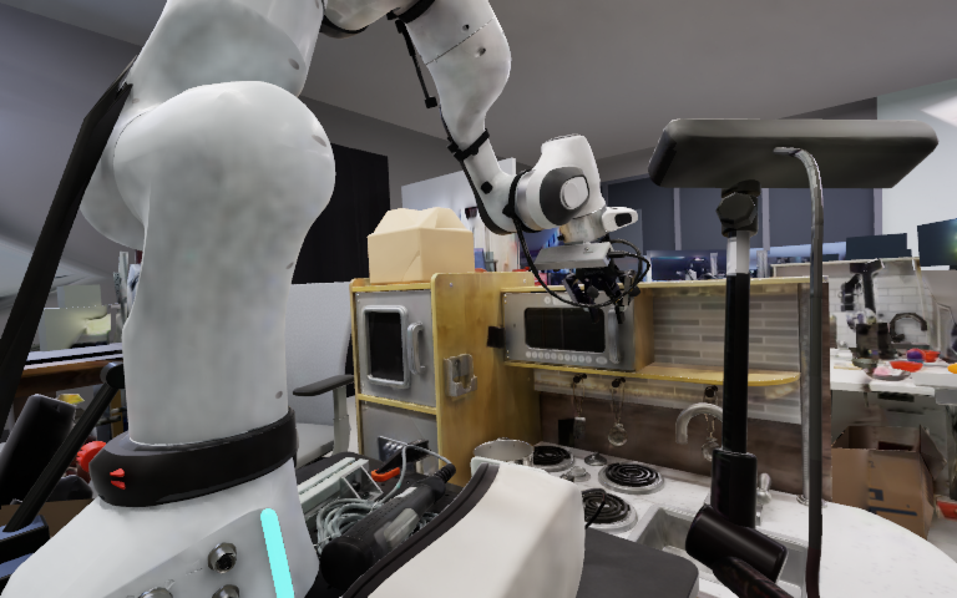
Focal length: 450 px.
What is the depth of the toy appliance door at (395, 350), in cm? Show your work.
Physical size ≈ 24.2 cm
Endpoints: (393, 291), (398, 401)
Size in pixels = √((398 - 393)² + (401 - 291)²) = 110 px
Depth = focal length × physical size / size in pixels = 450 × 24.2 / 110 = 99.0 cm
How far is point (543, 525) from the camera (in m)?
0.27
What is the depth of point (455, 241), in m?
1.01
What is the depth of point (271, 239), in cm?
30.4
